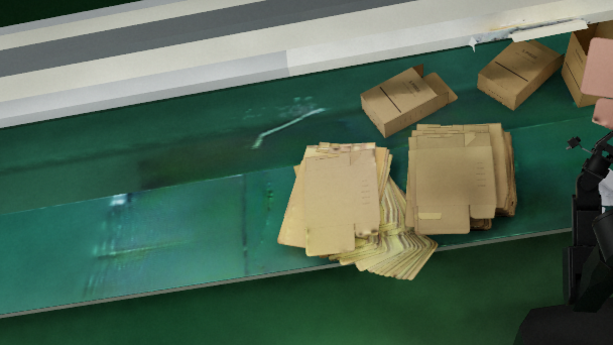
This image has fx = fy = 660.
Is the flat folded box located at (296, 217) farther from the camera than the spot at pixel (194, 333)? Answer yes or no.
No.
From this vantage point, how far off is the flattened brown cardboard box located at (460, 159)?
218cm.
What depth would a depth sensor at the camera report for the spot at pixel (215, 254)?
223cm.
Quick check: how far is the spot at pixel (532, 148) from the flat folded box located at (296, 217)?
85cm.
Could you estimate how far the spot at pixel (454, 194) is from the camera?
212cm.
